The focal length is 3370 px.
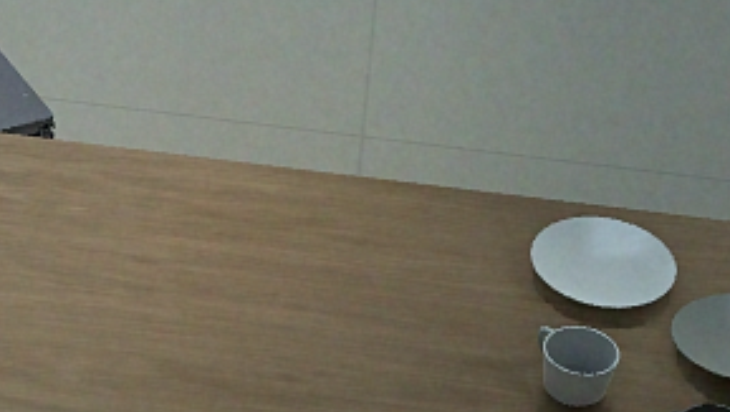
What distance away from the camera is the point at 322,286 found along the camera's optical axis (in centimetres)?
363.8

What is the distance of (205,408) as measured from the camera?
3.46 metres

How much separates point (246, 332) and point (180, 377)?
0.351ft

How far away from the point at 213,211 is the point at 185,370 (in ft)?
0.91

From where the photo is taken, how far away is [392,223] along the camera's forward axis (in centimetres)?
374.2

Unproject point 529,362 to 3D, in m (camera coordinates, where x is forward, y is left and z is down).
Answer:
(3.574, -0.174, 0.166)

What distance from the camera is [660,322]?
365.4cm

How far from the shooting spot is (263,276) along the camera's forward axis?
11.946 feet

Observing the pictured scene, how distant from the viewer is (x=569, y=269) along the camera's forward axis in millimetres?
3701

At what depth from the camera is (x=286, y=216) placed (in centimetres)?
373.2

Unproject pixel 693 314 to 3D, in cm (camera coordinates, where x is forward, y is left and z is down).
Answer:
(365.2, -35.4, 11.7)

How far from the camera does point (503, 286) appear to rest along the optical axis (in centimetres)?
367.3
